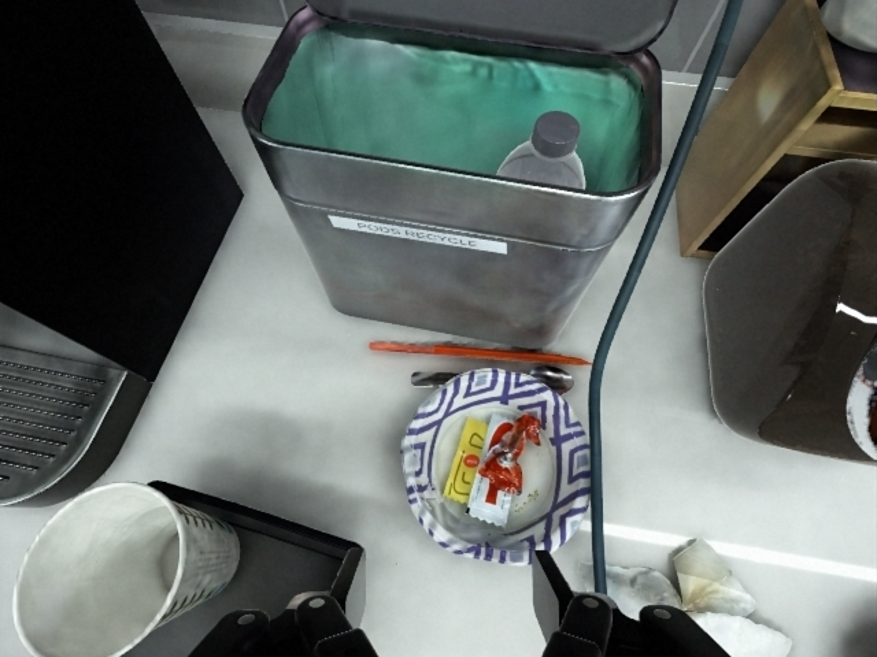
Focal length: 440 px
In the left-right direction, the red wrapper at <510, 442> is displaced from the claw by 5.6 centimeters right.
In the left-right direction, the white packet at <485, 494> is displaced from the claw by 3.5 centimeters right.
In the left-right direction, point <481, 626> is displaced from the claw by 2.8 centimeters right.
In the left-right direction, the paper cup at <154, 542> is displaced from the claw by 21.7 centimeters left.
In the left-right direction, the patterned bowl at <425, 471> is displaced from the claw by 1.5 centimeters left.
In the left-right direction, the orange stick at <483, 355> is displaced from the claw by 3.7 centimeters right.
